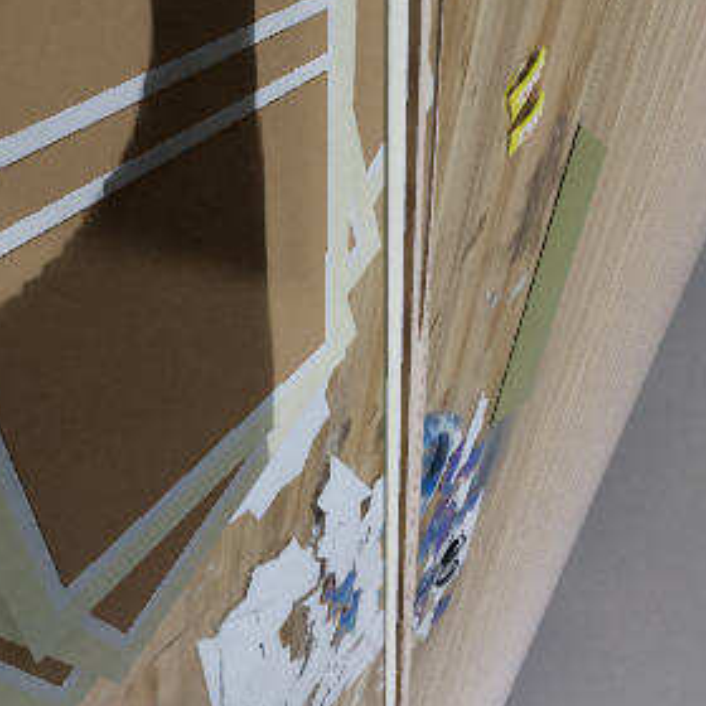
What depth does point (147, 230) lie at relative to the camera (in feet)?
0.65

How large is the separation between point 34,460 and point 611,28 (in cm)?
59.7

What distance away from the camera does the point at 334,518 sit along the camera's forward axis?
51.3 centimetres

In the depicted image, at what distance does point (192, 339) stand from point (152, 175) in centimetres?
5.3

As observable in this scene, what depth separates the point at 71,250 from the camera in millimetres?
180

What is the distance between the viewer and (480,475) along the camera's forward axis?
0.88m

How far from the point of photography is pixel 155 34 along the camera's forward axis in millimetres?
179

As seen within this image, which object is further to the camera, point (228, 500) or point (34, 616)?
point (228, 500)

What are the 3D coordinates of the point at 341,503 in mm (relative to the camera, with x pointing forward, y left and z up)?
(514, 7, -98)

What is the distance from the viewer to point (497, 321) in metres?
0.69

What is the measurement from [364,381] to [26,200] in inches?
12.81

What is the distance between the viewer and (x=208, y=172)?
0.21 m

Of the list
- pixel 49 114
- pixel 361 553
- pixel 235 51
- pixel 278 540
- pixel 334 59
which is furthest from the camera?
pixel 361 553

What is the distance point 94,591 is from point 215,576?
0.17 m

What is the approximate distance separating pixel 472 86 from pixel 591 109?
0.27 meters

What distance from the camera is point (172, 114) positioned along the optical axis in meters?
0.19

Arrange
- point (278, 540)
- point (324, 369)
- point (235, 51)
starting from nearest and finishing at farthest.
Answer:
point (235, 51) < point (324, 369) < point (278, 540)

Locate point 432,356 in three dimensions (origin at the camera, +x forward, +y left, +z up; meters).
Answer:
(0.572, -0.057, -0.004)

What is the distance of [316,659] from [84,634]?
0.39m

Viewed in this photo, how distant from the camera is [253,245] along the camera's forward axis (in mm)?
240

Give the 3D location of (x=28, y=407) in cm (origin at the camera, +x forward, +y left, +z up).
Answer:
(18.5, 7.3, -1.3)

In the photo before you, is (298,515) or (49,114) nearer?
(49,114)

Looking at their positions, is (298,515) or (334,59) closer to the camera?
(334,59)
